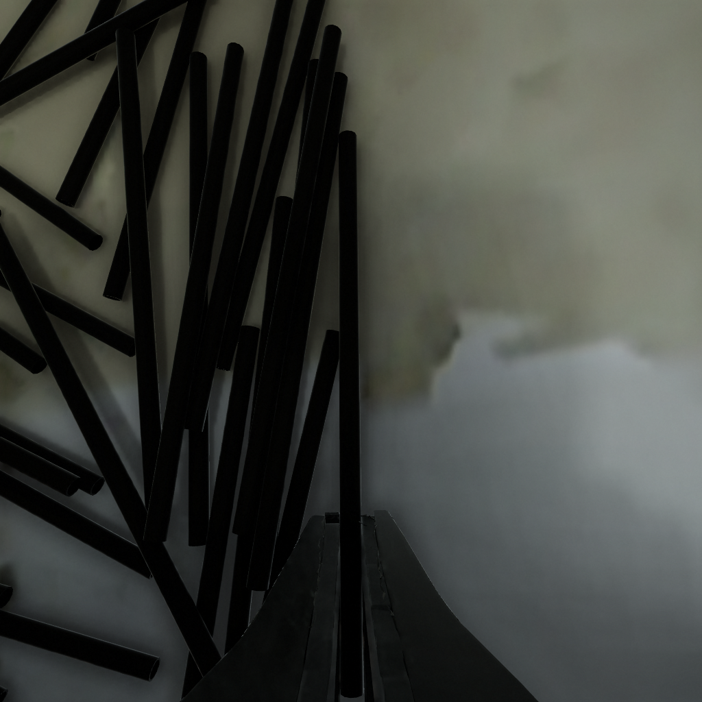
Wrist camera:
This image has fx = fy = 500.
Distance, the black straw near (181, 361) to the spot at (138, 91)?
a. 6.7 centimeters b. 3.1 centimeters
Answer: a. 6.7 centimeters
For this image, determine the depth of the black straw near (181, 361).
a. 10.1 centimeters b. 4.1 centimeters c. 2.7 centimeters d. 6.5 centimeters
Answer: a. 10.1 centimeters
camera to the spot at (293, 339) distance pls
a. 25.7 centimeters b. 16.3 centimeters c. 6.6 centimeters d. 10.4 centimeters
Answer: d. 10.4 centimeters
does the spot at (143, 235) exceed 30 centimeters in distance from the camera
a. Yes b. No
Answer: b. No
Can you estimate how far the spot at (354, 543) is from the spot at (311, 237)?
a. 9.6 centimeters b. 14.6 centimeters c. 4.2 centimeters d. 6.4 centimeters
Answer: d. 6.4 centimeters
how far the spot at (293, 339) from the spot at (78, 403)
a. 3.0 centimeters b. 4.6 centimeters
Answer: b. 4.6 centimeters
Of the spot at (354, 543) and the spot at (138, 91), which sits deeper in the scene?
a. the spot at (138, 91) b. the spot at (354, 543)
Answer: a. the spot at (138, 91)
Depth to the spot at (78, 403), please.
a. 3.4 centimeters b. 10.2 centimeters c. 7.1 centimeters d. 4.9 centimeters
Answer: b. 10.2 centimeters
